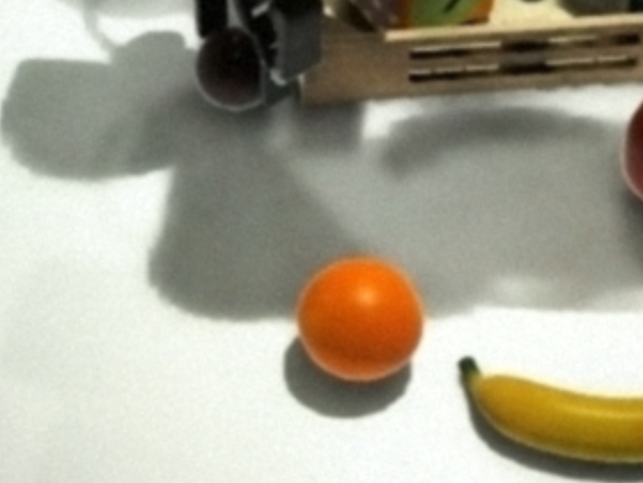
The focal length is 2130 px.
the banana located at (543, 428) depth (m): 1.19
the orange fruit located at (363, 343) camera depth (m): 1.19
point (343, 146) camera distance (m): 1.36
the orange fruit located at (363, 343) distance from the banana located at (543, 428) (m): 0.11
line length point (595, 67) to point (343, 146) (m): 0.17
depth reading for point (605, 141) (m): 1.37
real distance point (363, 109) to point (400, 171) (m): 0.06
